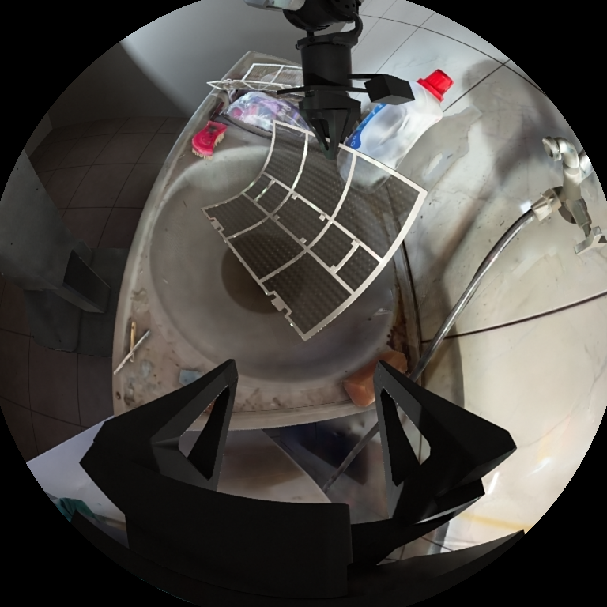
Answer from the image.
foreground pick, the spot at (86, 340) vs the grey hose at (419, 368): the grey hose at (419, 368)
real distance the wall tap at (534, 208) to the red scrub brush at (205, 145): 50.7 cm
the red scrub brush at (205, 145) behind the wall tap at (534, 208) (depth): 15.1 cm
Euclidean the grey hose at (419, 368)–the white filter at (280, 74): 80.3 cm
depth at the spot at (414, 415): 6.3 cm
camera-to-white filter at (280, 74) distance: 38.9 cm
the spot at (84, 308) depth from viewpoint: 59.3 cm
